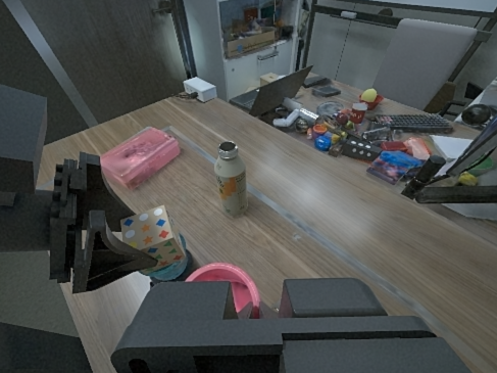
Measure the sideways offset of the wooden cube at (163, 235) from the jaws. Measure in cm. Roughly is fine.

left: 11

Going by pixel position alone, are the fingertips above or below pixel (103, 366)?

above

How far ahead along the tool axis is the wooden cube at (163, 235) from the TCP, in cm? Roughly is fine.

11

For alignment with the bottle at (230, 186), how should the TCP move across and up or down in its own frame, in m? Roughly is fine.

left: 0.04 and down: 0.02

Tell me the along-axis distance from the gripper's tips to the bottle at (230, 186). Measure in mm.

312

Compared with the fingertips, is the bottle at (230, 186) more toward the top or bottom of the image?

top

